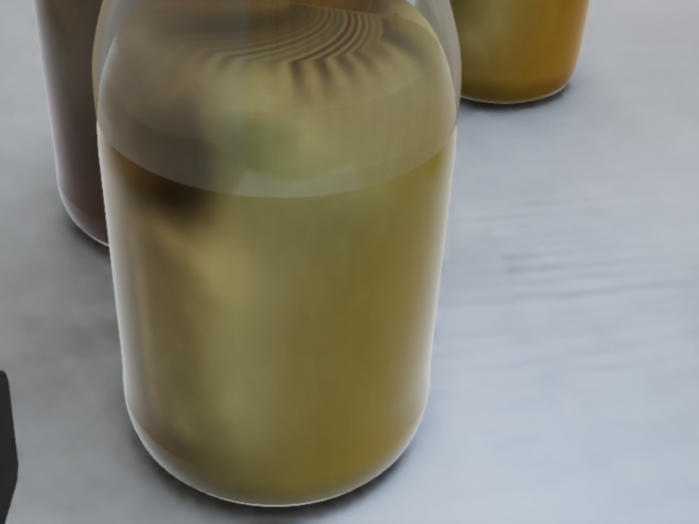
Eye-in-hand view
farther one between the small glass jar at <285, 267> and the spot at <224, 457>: the spot at <224, 457>
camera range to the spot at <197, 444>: 0.193 metres
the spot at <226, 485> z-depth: 0.196 metres
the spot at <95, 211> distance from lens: 0.259 metres
